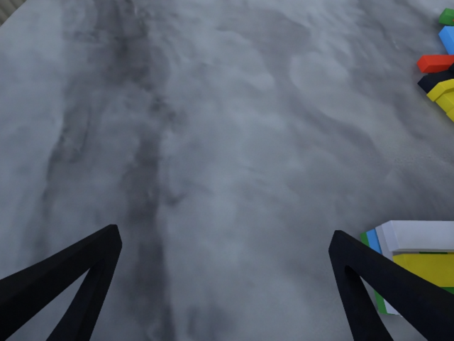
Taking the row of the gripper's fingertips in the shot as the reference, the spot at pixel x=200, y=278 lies below it.
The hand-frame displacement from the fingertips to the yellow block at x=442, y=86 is 20.5 centimetres right, 4.3 centimetres up and 15.5 centimetres forward.
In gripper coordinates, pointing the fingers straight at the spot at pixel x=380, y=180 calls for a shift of 12.9 centimetres right and 2.1 centimetres down.
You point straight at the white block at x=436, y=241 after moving 11.9 centimetres right and 1.8 centimetres down.
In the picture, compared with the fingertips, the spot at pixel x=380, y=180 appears higher.
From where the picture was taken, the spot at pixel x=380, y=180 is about 19.3 centimetres away.
